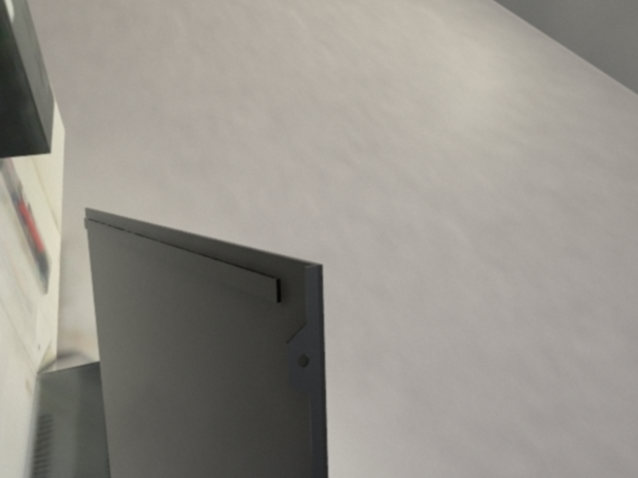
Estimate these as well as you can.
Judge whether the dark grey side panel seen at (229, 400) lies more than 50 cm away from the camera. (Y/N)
N

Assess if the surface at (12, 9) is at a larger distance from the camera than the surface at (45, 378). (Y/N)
N

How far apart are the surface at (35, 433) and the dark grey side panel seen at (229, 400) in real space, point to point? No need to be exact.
approx. 62 cm

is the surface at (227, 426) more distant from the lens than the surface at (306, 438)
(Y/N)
Y

